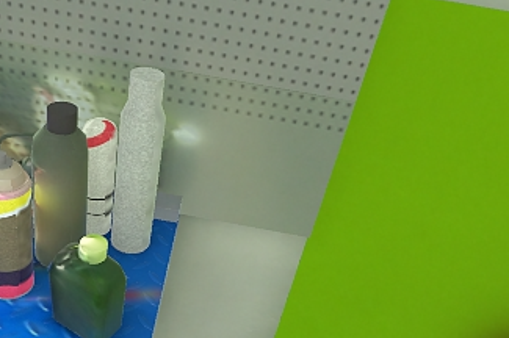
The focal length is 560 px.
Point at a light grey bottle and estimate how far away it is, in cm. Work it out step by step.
Position in the image: (132, 171)
Edges: (117, 157), (159, 162)
Size in the image = sqrt((159 - 117)^2 + (162 - 157)^2) = 42 px
Physical size ≈ 5.7 cm
Distance from the camera = focal length * physical size / size in the image = 560 * 5.7 / 42 = 76.0 cm
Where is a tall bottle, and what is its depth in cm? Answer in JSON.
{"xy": [55, 202], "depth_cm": 72.5}
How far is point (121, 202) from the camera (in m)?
0.80
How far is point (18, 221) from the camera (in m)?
0.68
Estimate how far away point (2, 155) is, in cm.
64.5
